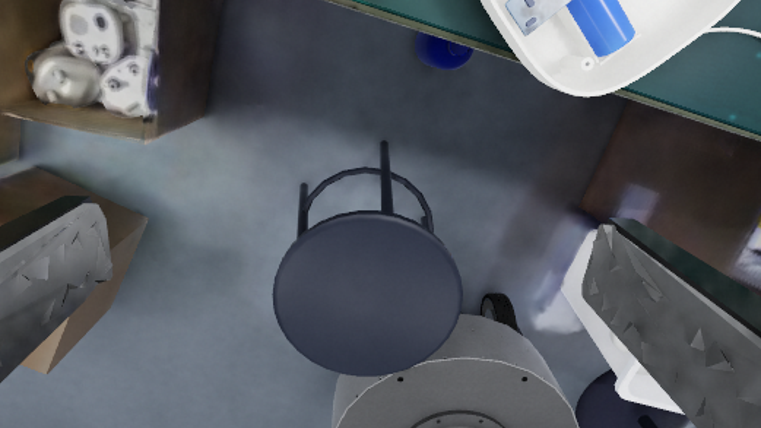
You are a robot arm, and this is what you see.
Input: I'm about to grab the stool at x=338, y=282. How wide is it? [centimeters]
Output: Around 28.2 cm
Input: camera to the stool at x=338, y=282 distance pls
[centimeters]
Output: Around 63.2 cm
